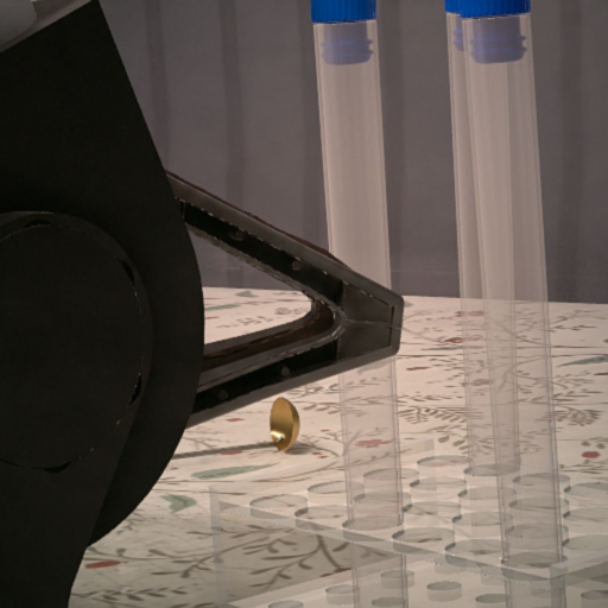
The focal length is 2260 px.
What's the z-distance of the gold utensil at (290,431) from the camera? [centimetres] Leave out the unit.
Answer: 81.7
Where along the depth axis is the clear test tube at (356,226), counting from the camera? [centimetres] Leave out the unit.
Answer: 53.7
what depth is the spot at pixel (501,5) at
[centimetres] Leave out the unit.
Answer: 49.0
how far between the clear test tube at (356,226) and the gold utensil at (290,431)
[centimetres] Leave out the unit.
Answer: 28.7
